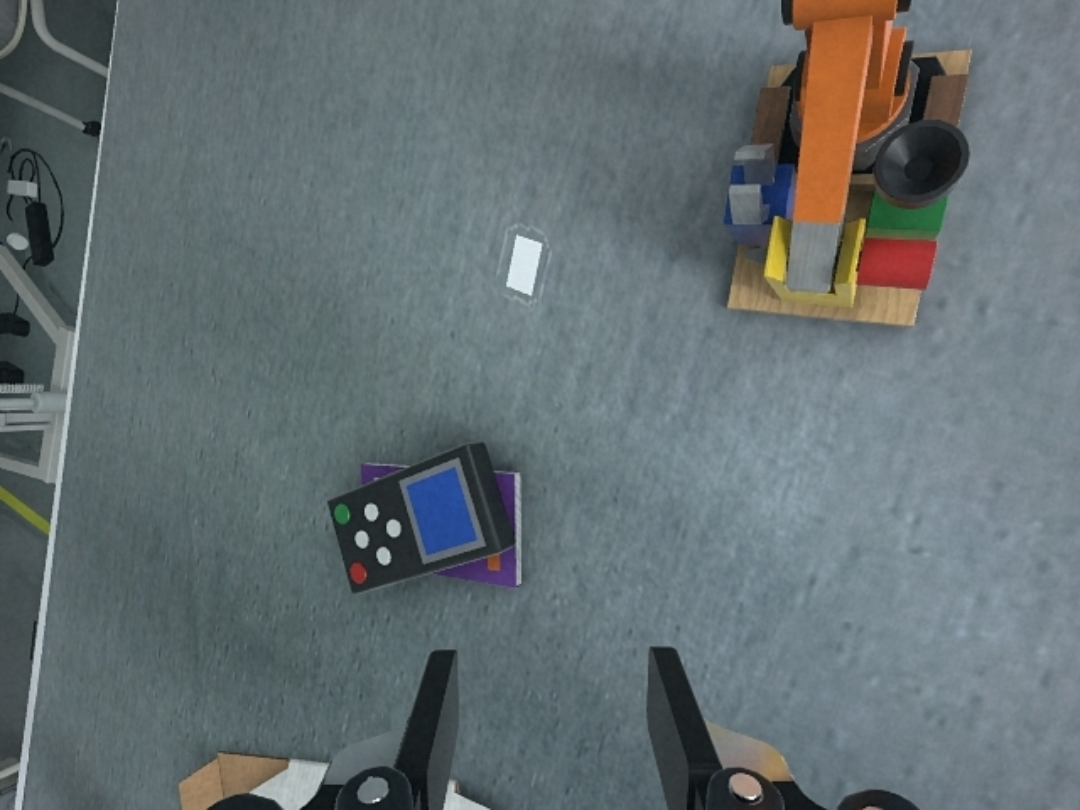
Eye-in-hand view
Query: What gripper opening do I need for the controller?
Result: 2.3 inches
Query: How far away does the sucker sit from the point where this was shot?
Result: 6.8 inches
Query: distance camera the controller
Result: 12.6 inches
